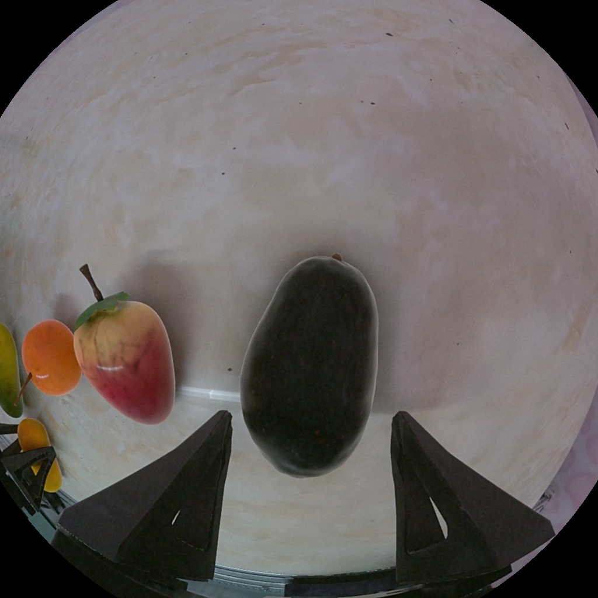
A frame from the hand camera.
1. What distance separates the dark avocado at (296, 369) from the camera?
6.4 centimeters
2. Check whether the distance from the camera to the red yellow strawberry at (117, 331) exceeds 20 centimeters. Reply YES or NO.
NO
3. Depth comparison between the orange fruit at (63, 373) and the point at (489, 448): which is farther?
the point at (489, 448)
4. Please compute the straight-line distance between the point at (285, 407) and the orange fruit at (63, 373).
14.0 centimeters
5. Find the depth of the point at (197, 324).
10.8 centimeters
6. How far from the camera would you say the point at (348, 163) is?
9.7 centimeters
